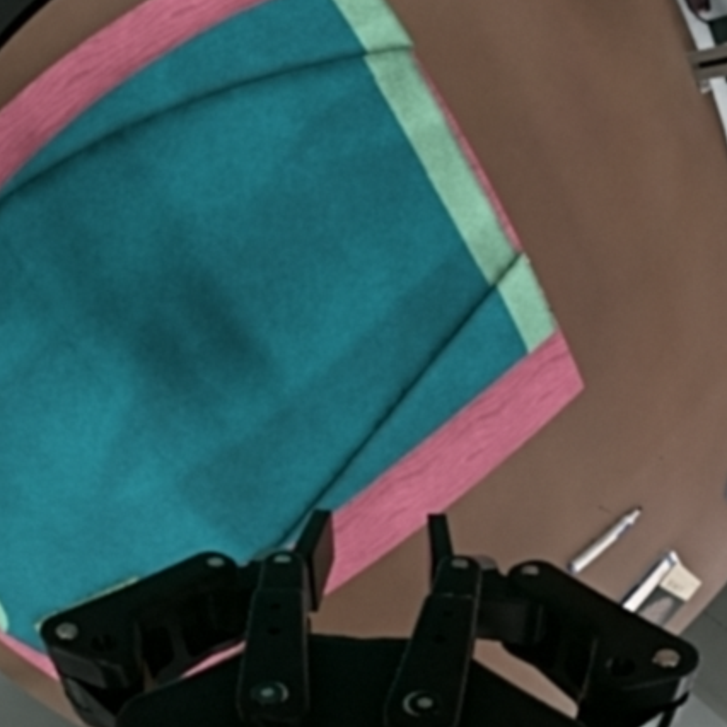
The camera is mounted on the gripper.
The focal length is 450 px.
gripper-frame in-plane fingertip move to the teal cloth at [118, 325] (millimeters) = left 135, then up 79
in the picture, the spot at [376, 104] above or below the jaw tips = above
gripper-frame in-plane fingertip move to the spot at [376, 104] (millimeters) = left 8, then up 195
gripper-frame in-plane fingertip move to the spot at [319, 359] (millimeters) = left 38, then up 61
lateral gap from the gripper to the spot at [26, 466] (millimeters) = left 207
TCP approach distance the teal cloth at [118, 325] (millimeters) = 36
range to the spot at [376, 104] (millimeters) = 214
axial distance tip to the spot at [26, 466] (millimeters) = 25
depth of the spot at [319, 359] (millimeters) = 234
